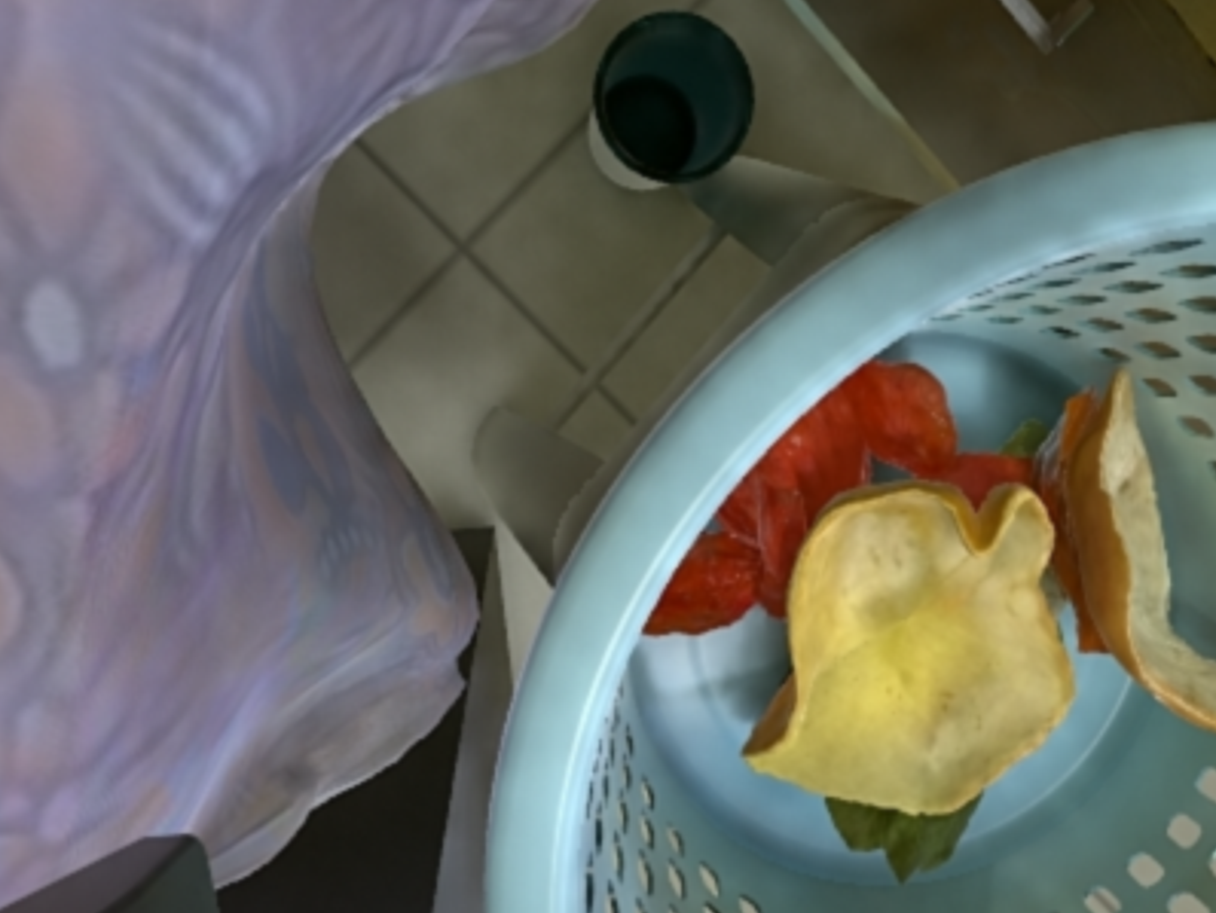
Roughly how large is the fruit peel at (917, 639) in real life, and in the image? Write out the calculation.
Physical span ≈ 9.2 cm
Edge pixels: (785, 602), (1074, 683)
Apparent span = √((1074 - 785)² + (683 - 602)²) = 300 px
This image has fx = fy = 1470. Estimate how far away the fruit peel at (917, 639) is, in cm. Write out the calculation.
Distance = focal length × physical span / apparent span = 1470 × 9.2 / 300 = 45.1 cm
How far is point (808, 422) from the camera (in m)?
0.452
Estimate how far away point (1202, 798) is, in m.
0.496
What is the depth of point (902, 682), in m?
0.473
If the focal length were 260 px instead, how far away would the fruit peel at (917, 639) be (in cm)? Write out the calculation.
Distance = focal length × physical span / apparent span = 260 × 9.2 / 300 = 8.0 cm
